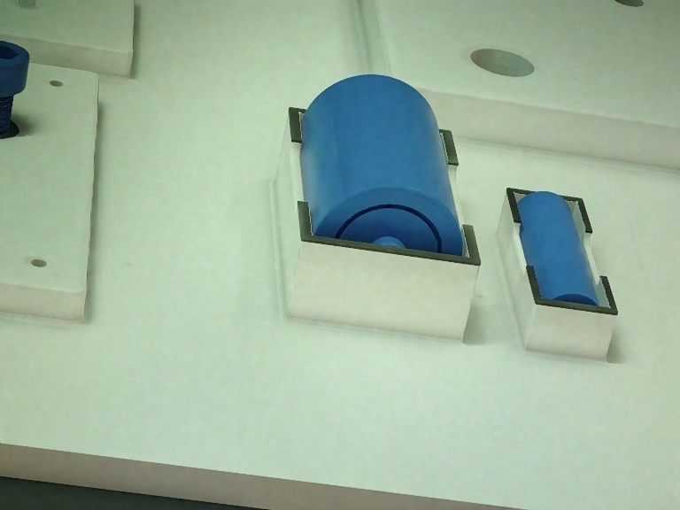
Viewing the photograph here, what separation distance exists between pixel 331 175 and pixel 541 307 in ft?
0.17

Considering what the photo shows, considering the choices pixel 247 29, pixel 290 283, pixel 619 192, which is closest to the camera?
pixel 290 283

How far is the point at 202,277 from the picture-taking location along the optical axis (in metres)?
0.55

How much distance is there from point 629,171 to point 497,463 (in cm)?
15.7

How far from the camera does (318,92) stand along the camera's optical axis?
65.1 cm

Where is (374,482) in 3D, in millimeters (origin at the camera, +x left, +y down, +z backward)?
(-7, 44, -492)

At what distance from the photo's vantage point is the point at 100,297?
1.759 feet

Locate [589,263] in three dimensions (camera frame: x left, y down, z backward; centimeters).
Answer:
(-5.6, 0.2, -57.2)

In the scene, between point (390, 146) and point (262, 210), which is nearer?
point (390, 146)

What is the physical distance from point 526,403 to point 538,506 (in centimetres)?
3.9

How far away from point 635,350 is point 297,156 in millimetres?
88

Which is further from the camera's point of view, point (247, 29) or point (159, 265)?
point (247, 29)

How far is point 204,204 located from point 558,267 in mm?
85

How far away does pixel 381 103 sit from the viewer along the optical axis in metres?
0.57

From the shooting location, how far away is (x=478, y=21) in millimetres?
678

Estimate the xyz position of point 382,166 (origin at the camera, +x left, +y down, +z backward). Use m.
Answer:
(-0.009, -0.019, -0.542)

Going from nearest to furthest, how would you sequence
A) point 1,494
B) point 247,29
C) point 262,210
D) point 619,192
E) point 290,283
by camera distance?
1. point 1,494
2. point 290,283
3. point 262,210
4. point 619,192
5. point 247,29

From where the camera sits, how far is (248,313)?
542 millimetres

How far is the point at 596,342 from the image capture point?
0.55m

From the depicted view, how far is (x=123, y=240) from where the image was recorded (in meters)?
0.56

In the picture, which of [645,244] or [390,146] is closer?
[390,146]

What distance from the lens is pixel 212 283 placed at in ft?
1.81
